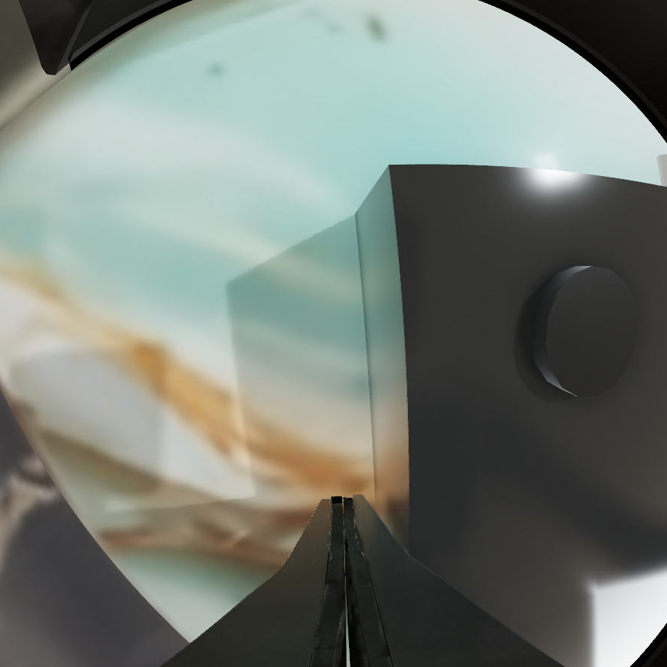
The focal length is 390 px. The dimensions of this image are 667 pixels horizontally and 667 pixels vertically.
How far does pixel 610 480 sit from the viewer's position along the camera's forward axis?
0.065m

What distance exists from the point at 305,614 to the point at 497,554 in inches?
1.72

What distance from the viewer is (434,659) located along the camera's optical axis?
0.101 feet

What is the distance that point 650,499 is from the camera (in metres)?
0.067

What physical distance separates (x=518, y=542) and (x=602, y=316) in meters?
0.046

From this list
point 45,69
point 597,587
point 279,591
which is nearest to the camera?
point 45,69

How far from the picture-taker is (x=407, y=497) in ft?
0.206

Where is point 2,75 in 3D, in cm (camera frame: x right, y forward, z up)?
(-9.0, 6.4, 7.3)

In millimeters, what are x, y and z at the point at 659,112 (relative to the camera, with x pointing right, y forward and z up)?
(13, 10, 9)

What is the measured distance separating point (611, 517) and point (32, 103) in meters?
0.196

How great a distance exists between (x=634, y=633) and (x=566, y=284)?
0.129 meters

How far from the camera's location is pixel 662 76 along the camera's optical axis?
0.010 meters

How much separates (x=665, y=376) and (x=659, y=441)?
0.015 meters

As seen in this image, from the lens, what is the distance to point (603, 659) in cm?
7.7

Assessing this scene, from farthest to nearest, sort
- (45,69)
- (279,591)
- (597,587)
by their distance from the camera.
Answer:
(597,587), (279,591), (45,69)

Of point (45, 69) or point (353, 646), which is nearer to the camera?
point (45, 69)

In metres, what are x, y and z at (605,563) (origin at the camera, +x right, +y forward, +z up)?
(0.067, 0.069, -0.056)

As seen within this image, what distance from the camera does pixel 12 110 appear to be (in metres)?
0.079

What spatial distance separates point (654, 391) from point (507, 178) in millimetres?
54

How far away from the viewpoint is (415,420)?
0.060 metres

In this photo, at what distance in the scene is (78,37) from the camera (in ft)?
0.034

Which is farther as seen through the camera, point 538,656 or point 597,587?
point 597,587
